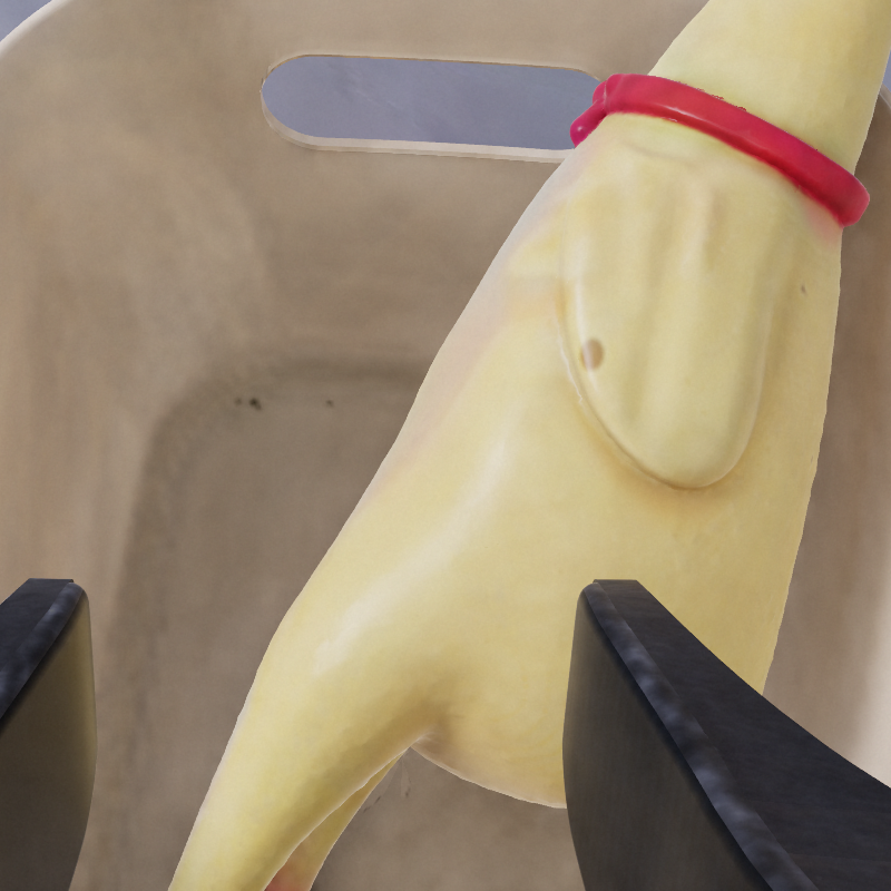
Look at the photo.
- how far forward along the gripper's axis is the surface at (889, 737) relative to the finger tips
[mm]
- Only counting the approach direction, the surface at (889, 737) is forward of the fingertip plane by 70 mm.
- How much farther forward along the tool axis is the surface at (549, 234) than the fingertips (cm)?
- For the fingertips to be even with the surface at (549, 234), the arm must advance 9.7 cm.
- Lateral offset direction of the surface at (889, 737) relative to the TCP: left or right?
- Measured against the claw, the surface at (889, 737) lies right.
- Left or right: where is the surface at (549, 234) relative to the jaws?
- Measured against the claw, the surface at (549, 234) lies right.
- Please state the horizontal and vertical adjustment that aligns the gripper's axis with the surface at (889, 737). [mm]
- To center the surface at (889, 737) on the tool axis, the gripper moves 92 mm right and 64 mm down.
